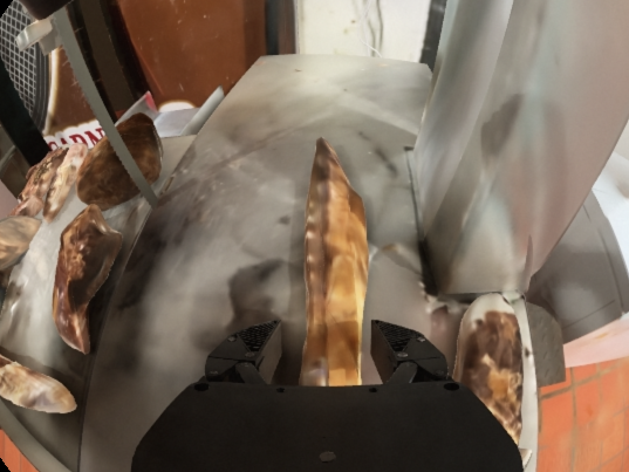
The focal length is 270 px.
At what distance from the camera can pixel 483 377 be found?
0.141m

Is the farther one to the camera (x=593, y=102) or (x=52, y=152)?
(x=52, y=152)

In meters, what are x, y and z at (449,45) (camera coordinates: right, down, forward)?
(0.114, -0.166, 0.173)

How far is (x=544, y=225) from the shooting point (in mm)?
140

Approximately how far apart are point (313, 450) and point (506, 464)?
0.036 meters

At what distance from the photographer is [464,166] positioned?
0.498 ft

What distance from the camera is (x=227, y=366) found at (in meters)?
0.104

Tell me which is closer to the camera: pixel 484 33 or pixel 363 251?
pixel 484 33

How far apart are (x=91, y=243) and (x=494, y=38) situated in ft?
1.229

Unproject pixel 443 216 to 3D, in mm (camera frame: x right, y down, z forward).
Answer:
(99, -15, 191)

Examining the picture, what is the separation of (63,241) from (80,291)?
0.061m

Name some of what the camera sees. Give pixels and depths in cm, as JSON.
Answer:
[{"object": "large meat chunk", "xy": [22, 227], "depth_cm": 26.0}, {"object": "cut rib", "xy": [61, 391], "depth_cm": 14.1}, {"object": "long golden-brown rib strip", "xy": [329, 268], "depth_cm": 20.1}, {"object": "saw blade", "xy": [109, 125], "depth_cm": 19.1}]

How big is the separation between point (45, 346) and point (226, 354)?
289mm

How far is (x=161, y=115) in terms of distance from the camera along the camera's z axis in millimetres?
639

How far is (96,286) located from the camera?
22.0 centimetres

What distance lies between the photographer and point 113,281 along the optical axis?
0.231 meters

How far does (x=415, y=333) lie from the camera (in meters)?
0.144

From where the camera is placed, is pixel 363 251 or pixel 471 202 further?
pixel 363 251
